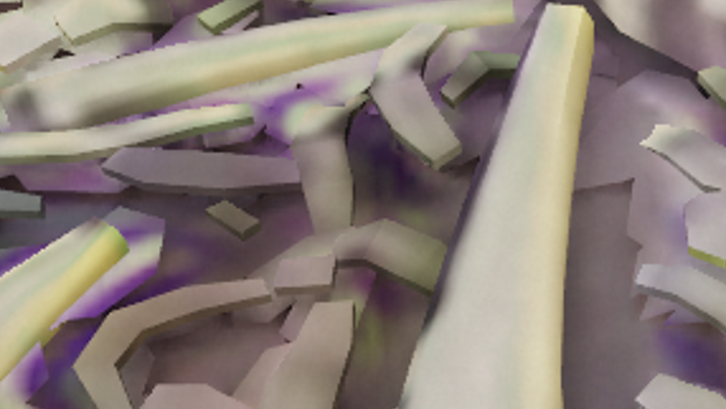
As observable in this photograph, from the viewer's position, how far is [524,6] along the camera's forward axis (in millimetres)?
173

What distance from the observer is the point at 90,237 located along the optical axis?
0.498 ft

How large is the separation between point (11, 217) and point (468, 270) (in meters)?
0.049

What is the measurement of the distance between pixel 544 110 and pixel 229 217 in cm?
3.4

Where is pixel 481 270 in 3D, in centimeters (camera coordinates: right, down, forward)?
(1.1, 0.6, 13.8)

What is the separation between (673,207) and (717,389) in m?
0.021

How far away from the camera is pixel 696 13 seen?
0.160m

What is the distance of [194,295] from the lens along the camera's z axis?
0.473ft

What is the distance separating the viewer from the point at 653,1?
0.163 metres

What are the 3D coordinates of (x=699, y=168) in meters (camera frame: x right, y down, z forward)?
(0.034, -0.004, 0.150)

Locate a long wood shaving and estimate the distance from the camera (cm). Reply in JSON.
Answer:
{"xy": [97, 92], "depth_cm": 17.1}

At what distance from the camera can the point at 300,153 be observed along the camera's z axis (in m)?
0.162

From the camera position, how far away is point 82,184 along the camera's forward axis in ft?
0.533

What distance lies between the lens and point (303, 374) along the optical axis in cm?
13.8
